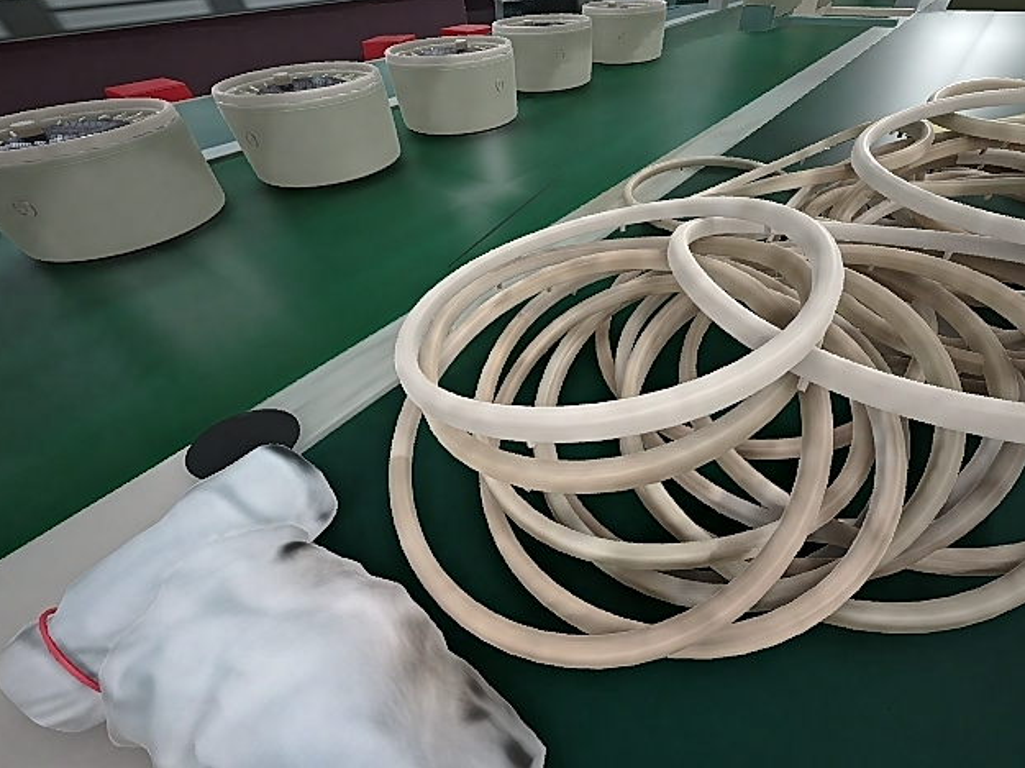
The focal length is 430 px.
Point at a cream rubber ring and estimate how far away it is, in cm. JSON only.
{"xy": [423, 394], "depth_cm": 10.9}
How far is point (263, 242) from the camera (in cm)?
32.5
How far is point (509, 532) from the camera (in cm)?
14.0
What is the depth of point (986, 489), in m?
0.123
